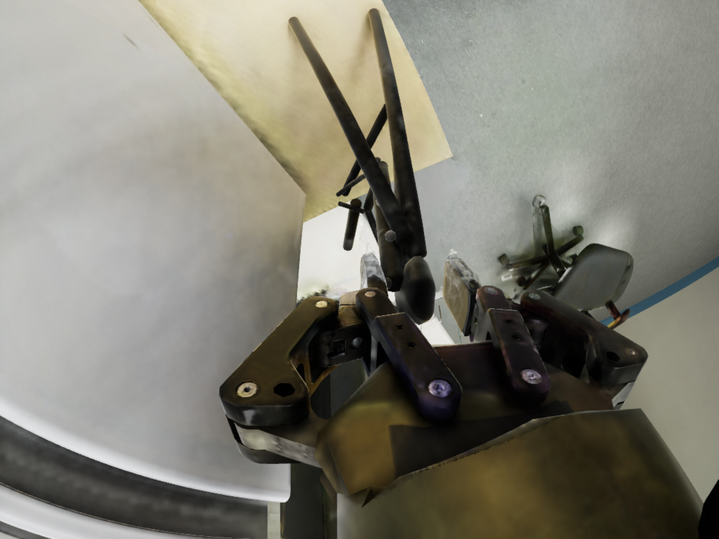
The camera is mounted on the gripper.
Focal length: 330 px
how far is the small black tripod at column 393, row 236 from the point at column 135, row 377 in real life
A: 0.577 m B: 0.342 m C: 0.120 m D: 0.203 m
C
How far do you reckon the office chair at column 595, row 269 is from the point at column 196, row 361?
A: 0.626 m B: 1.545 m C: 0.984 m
B
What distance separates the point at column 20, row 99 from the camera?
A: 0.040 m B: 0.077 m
B
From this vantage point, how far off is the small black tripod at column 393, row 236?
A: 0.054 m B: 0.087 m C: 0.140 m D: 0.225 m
C
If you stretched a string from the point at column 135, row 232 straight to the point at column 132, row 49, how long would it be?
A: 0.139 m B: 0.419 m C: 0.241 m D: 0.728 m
A
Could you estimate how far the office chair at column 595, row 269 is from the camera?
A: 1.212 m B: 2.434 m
A
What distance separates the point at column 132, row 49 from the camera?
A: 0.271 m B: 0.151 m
B
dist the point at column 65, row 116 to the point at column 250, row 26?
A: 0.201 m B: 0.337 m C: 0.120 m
A
